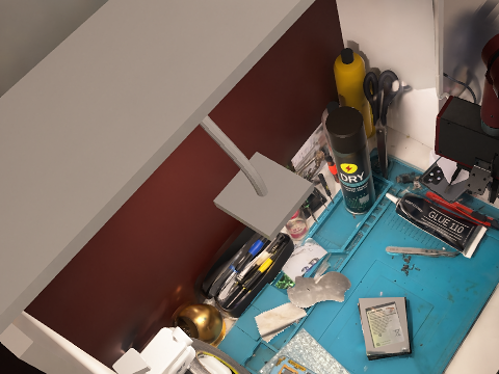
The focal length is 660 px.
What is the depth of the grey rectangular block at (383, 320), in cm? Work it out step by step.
Actual size ≈ 8.6 cm
Edge pixels: (381, 297), (387, 354)
Size in pixels = √((387 - 381)² + (354 - 297)²) = 57 px
Distance = focal length · actual size / size in pixels = 660 · 8.6 / 57 = 99.6 cm
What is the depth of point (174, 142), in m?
0.568
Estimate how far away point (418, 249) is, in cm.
105.1
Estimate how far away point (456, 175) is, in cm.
105.8
